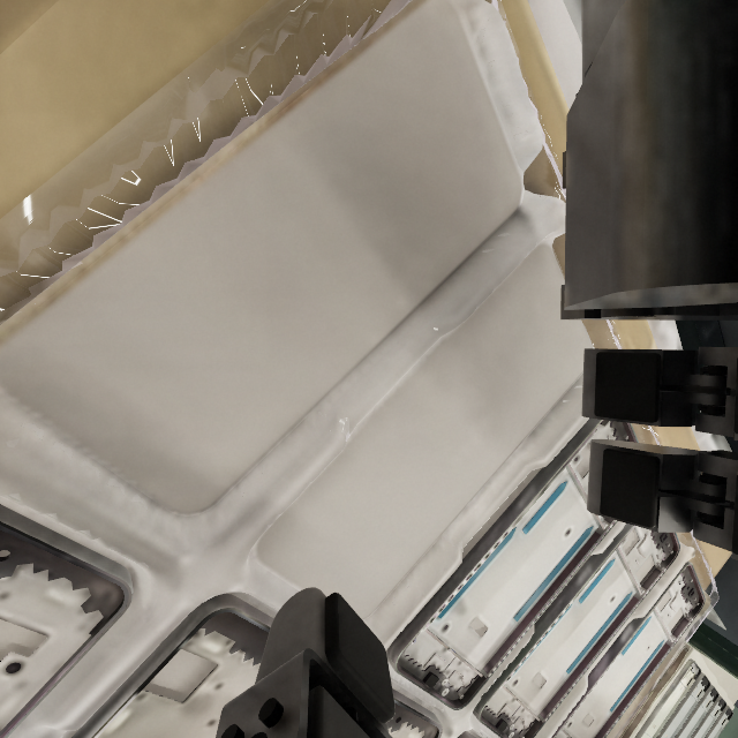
Okay, the spot at (513, 403) versus the spot at (31, 43): which one's closer to the camera?
The spot at (31, 43)
Tell me how far into the scene the spot at (567, 281) sits, measured from the camera.
5.8 cm
please estimate depth for the spot at (682, 481)
14.4 cm
Along the viewing direction, how far away is the spot at (392, 680)?
24.1 cm
Tell me the distance from the viewpoint to the spot at (409, 266).
17.3 cm
What's the camera depth reading for the spot at (69, 497)?
13.2 cm
I'd like to know the distance between the spot at (682, 481) and the spot at (31, 43).
19.6 cm
